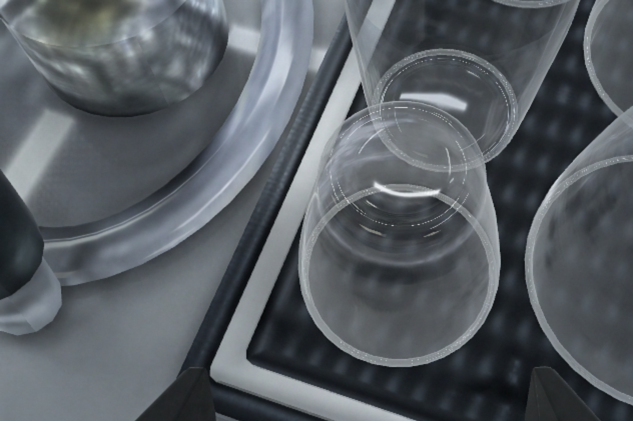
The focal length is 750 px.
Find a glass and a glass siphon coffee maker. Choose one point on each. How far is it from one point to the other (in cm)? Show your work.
Glass: at (412, 181), depth ≈ 15.0 cm
Glass siphon coffee maker: at (124, 231), depth ≈ 20.7 cm
Difference in the image plane ≈ 7.9 cm
Depth difference = 20.7 - 15.0 = 5.7 cm
Straight-line distance = √(difference in the image plane² + depth difference²) = √(7.9² + 5.7²) = 9.7 cm
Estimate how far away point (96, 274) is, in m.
0.204
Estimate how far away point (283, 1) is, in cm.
24.3
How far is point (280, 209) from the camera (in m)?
0.209
